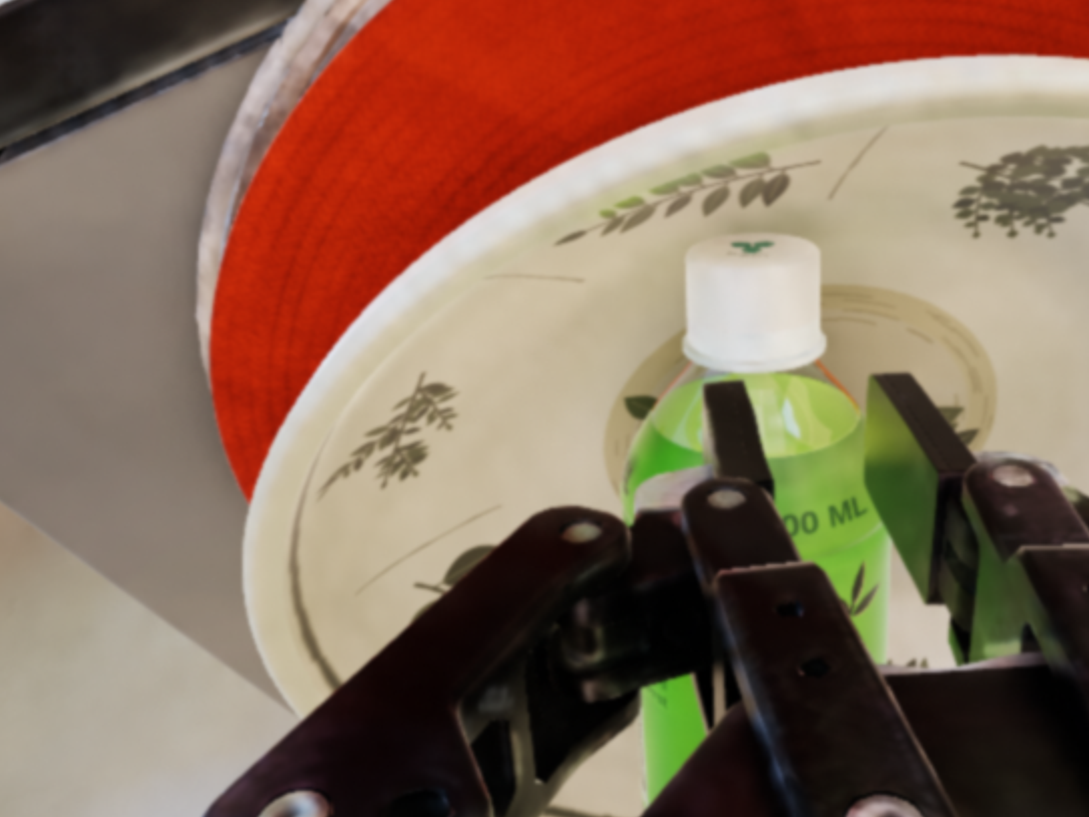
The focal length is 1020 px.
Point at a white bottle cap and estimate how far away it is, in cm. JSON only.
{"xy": [735, 269], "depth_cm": 21.2}
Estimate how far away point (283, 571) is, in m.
0.250
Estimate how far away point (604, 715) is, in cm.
12.5
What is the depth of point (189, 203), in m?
0.268
